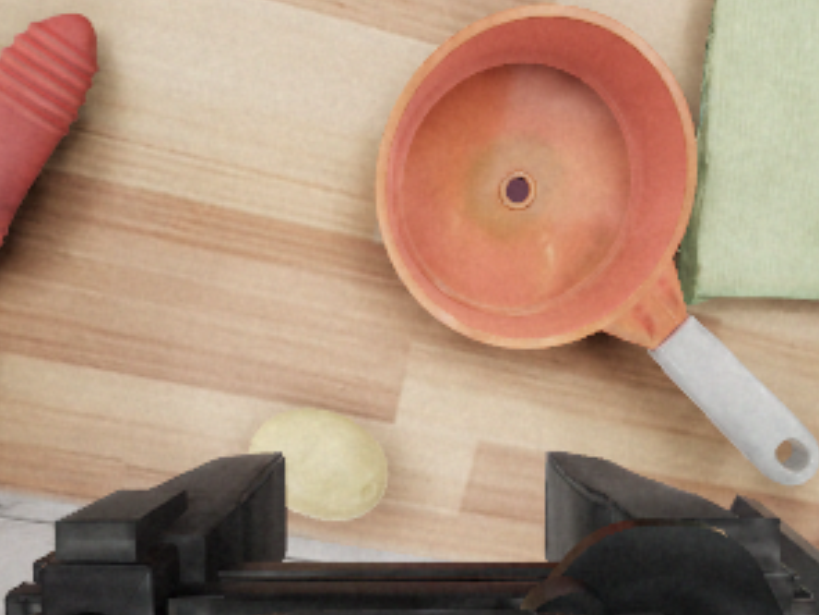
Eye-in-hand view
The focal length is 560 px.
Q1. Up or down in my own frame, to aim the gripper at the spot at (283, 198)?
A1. up

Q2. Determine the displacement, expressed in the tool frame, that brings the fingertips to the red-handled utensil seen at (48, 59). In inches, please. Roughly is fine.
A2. left by 4 in; up by 4 in; forward by 1 in

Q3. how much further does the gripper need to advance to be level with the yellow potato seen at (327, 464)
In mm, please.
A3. 45 mm

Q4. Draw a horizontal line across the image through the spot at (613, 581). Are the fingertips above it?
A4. yep

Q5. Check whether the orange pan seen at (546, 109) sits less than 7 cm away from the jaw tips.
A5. nope

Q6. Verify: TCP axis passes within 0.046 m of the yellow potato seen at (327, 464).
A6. yep

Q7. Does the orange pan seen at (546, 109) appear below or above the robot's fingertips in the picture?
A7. above

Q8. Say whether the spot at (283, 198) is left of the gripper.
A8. yep

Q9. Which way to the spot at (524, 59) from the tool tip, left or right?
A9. right

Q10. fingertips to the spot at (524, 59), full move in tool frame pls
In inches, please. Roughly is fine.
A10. right by 1 in; up by 4 in; forward by 2 in

